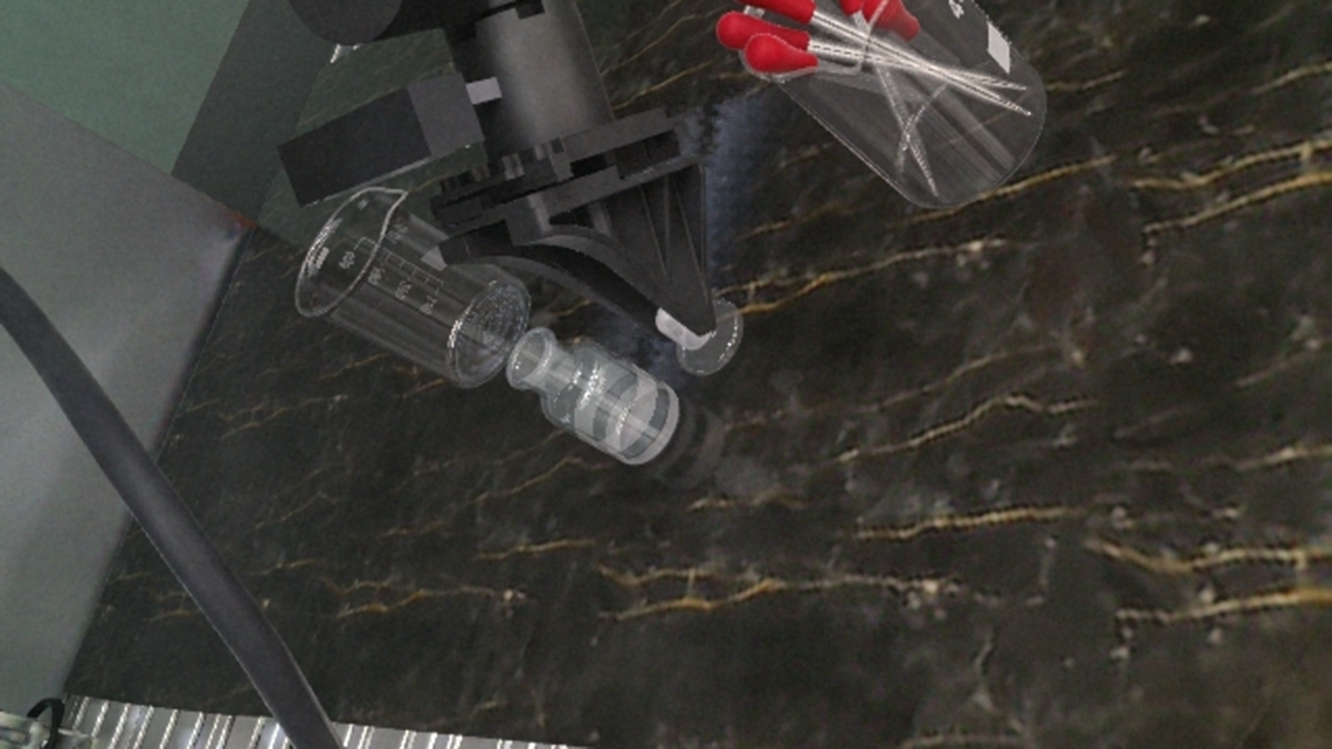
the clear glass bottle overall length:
8.6 cm.
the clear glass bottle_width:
4.3 cm.
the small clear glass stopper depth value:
58.1 cm.
